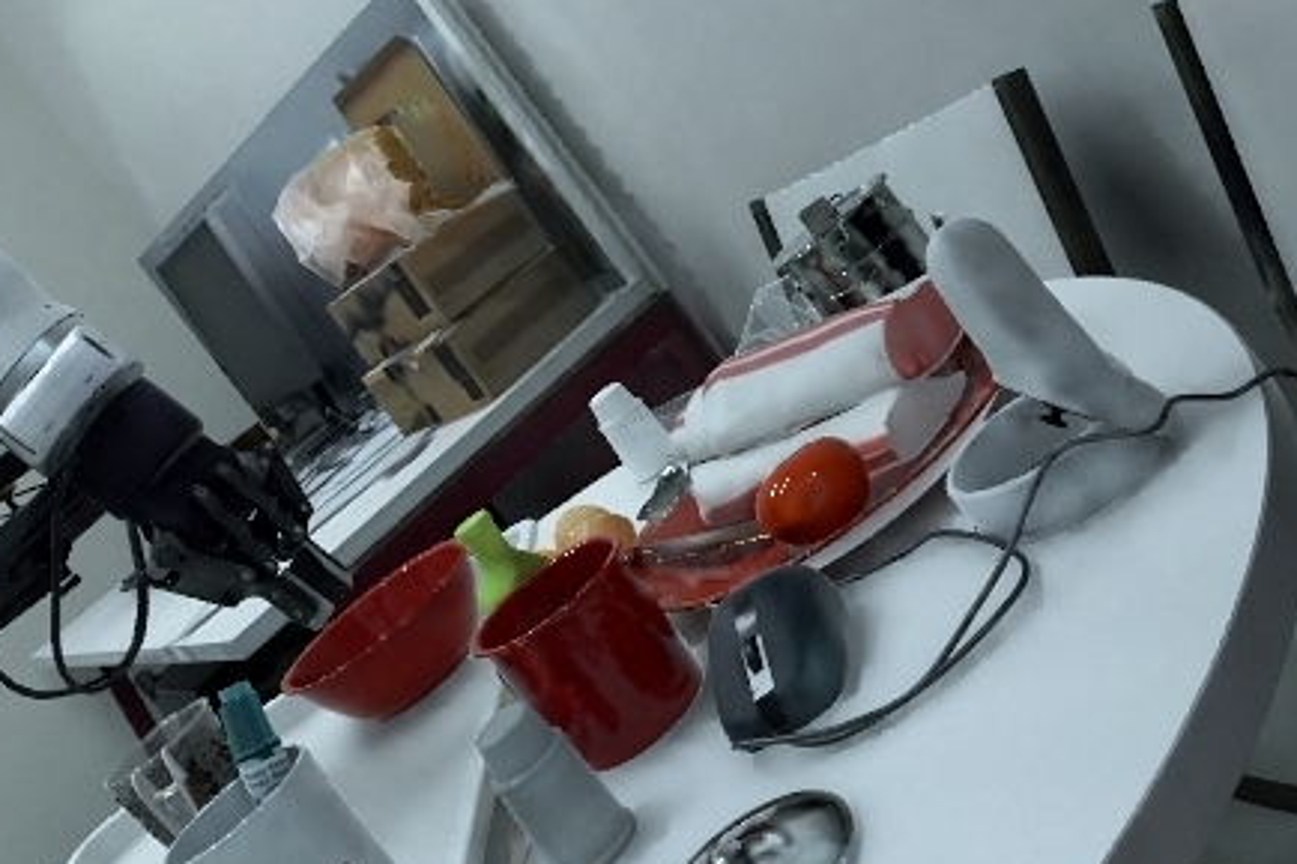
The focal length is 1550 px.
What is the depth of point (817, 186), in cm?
172.3
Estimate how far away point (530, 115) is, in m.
2.125
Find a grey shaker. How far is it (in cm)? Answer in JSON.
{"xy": [542, 805], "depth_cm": 65.0}
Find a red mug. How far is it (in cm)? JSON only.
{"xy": [629, 656], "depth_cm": 72.9}
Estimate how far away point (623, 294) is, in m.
2.117
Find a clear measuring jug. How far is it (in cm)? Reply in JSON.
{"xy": [171, 802], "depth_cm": 97.2}
